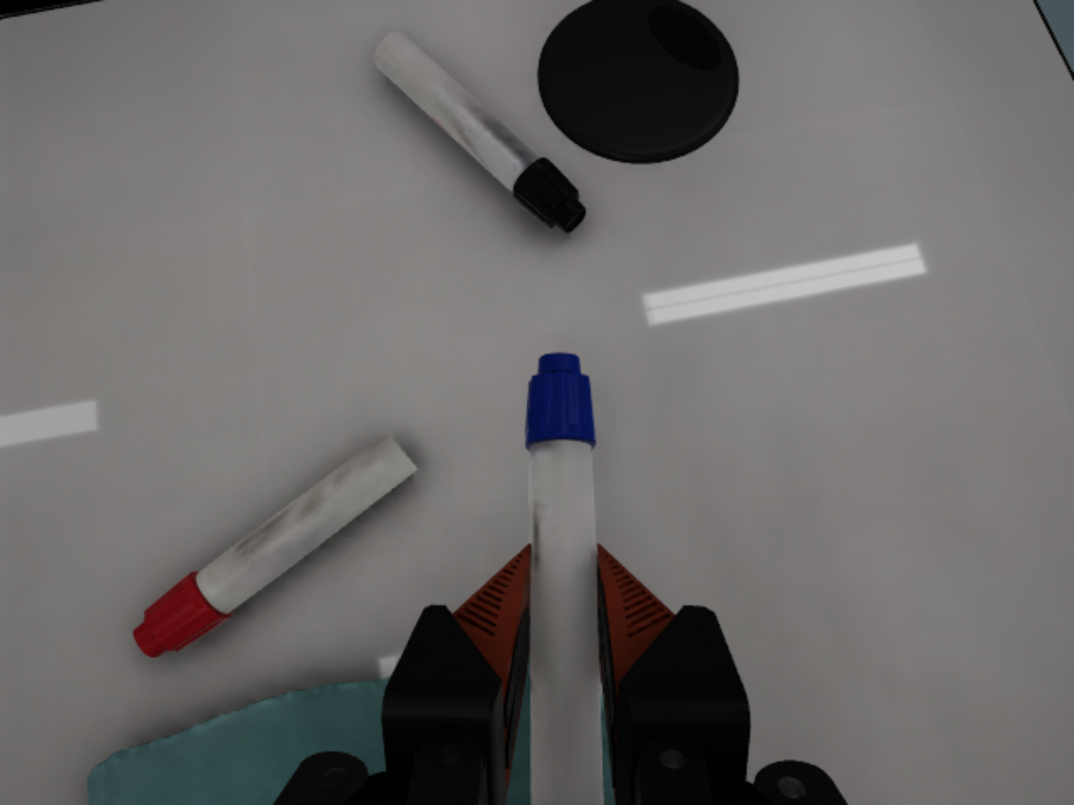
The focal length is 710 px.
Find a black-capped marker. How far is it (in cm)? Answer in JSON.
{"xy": [527, 178], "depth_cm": 28.4}
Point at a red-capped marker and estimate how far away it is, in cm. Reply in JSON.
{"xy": [306, 527], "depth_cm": 25.0}
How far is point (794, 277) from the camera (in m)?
0.294
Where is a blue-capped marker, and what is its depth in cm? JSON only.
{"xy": [574, 639], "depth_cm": 18.1}
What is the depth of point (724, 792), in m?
0.121
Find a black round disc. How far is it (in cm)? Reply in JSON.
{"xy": [635, 123], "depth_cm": 31.0}
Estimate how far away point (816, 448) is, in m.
0.275
